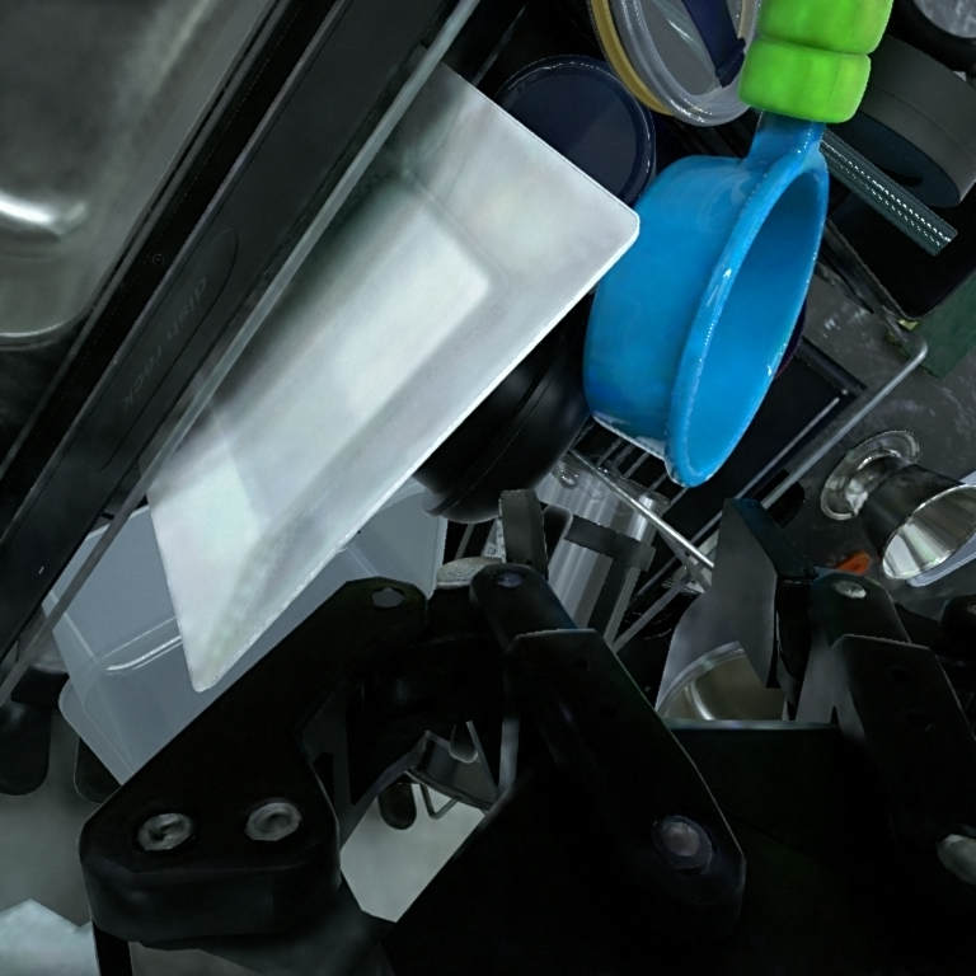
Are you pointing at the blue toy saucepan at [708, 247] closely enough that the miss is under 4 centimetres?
no

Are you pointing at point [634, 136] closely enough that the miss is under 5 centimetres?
no

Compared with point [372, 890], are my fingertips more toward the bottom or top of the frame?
The fingertips are closer to the top edge than point [372, 890].

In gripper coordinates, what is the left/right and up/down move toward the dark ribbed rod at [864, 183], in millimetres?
Aligning the claw with the dark ribbed rod at [864, 183] in the end effector's frame takes 97 millimetres to the right and 66 millimetres up.

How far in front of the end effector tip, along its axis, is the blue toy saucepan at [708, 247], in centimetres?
9.3 centimetres or so.

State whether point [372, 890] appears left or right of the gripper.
Hmm, left.

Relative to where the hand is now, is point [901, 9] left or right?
Confirmed: right.

